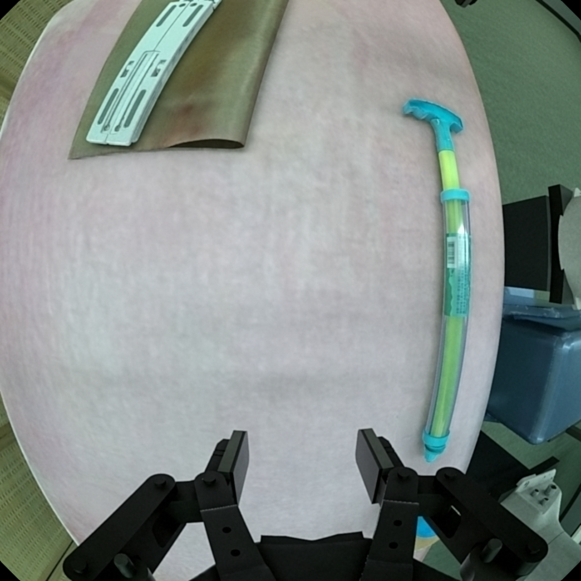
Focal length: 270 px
Operator: If I wanted my jaws lined up with the long tubular toy @ (450, 347), how far would I slide sideways? Use a full sentence.
Robot: I need to move sideways to line up with the long tubular toy @ (450, 347), and the move is 148 mm right.
Operator: Estimate the straight-line distance from the gripper tips to the white folded laptop stand @ (145, 74). Use a full sentence.
Robot: Measured from the fingertips, the white folded laptop stand @ (145, 74) is 352 mm away.
Operator: I need the distance between the fingertips and the spot at pixel (438, 259). Use a full sentence.
Robot: From the end effector fingertips to the spot at pixel (438, 259) it is 220 mm.
Operator: Tell me how much farther the gripper must advance to line up with the long tubular toy @ (450, 347). Use a full sentence.
Robot: The axial distance from the jaws to the long tubular toy @ (450, 347) is 106 mm.
Operator: Should you shift left or right to be lined up with the spot at pixel (15, 285)? Use a full sentence.
Robot: In the photo, the spot at pixel (15, 285) is found to the left of the gripper.
Operator: How much lateral travel brings the tool tip in line with the spot at pixel (417, 299)? Use a full sentence.
Robot: With respect to the gripper tips, the lateral displacement of the spot at pixel (417, 299) is 118 mm right.
